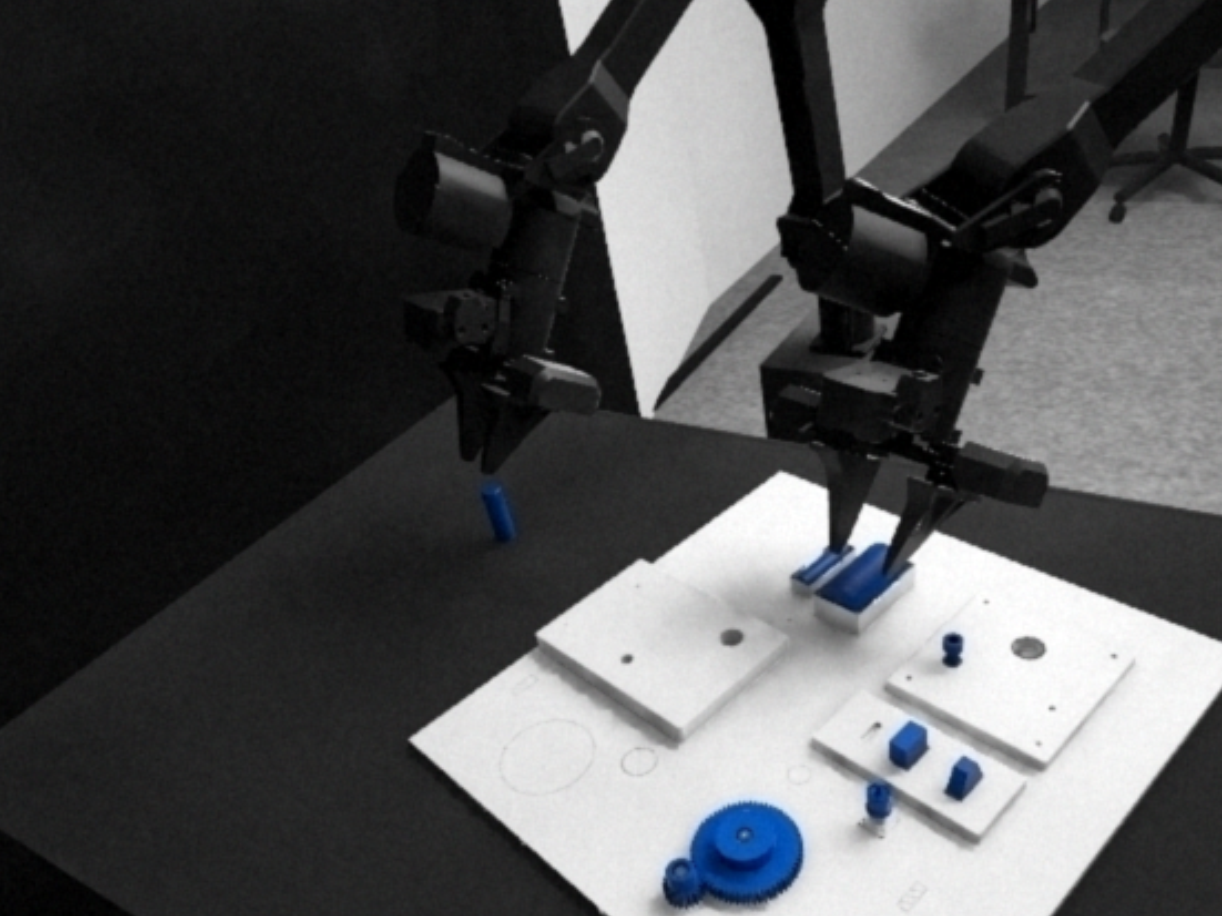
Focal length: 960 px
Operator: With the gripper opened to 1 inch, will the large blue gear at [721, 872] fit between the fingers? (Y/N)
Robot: N.
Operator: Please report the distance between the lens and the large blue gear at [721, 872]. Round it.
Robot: 21 inches.
